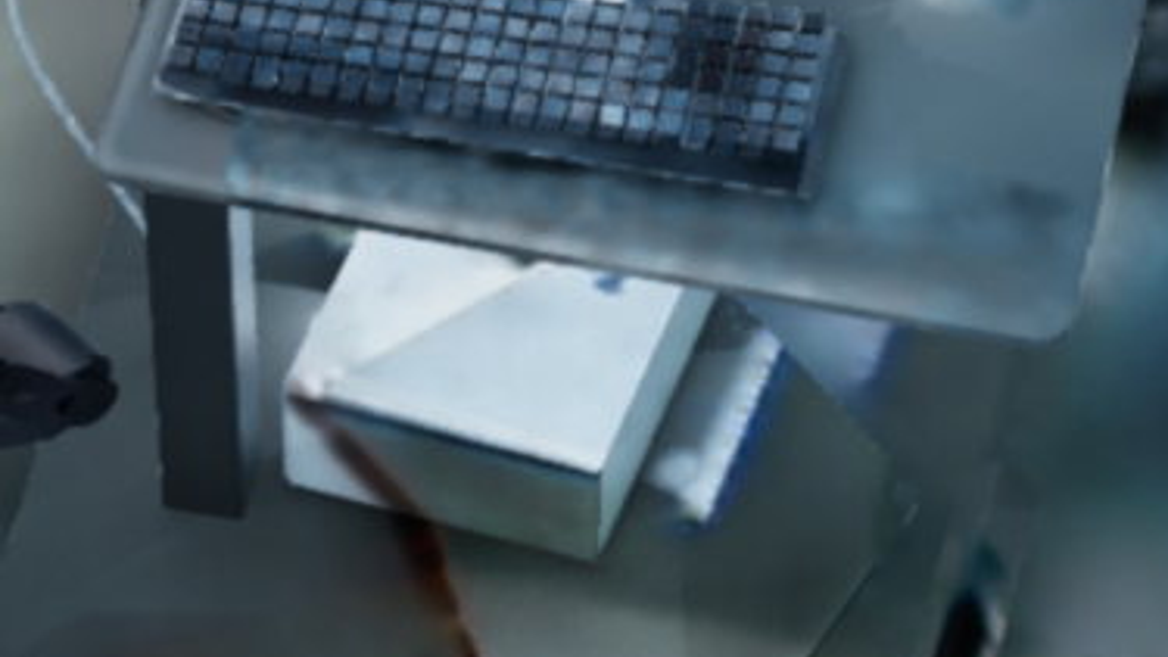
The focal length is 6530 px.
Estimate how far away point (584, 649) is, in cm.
503.8
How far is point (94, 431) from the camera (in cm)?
513.8
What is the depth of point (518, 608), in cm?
505.8
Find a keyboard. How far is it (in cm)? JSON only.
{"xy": [711, 98], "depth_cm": 432.0}
